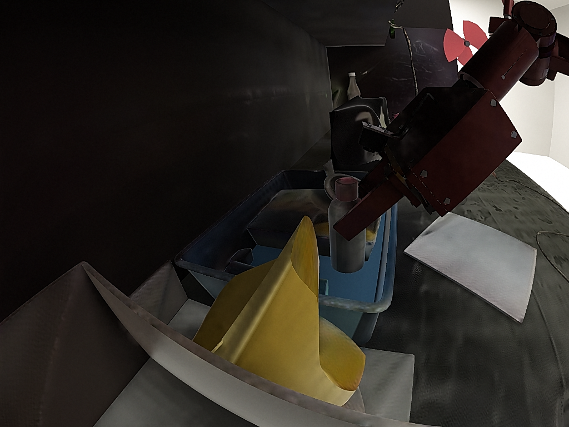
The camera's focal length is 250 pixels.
**Question:** How far is the surface at (140, 349) from me, looking through this camera?
**Answer:** 204 mm

**Question:** Camera distance of the white paper sheet at (455, 256)?
**Answer:** 296 mm

**Question:** Calculate the distance from the white paper sheet at (455, 256) to the surface at (437, 159).
**Answer:** 236 mm

**Question:** Which one is closer up, the surface at (284, 354) or the surface at (98, 385)?
**Answer:** the surface at (284, 354)

**Question:** Figure out the depth difference between the surface at (437, 159) and the closer surface at (428, 426)
**Answer:** 83 mm

**Question:** Between the surface at (472, 112) and the surface at (388, 358), which is at greater depth?
**Answer:** the surface at (388, 358)

